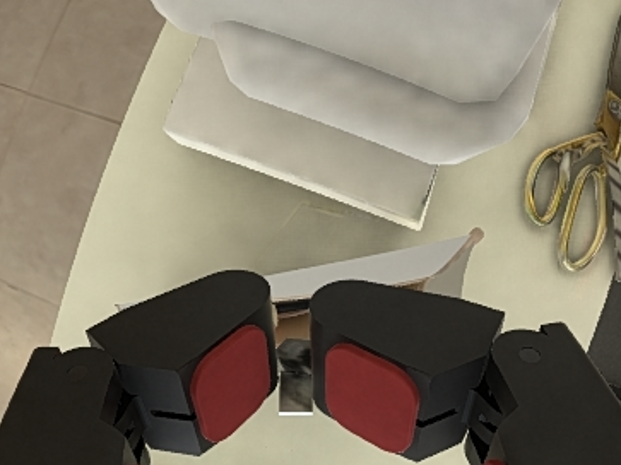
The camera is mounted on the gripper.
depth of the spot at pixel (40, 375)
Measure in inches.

4.7 in

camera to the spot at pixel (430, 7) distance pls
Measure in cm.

9.5 cm

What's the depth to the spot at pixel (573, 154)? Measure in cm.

34.0 cm

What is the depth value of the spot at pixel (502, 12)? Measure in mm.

89 mm

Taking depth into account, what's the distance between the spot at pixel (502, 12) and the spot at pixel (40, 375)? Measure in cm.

13.9 cm

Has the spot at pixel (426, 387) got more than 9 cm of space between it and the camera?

yep

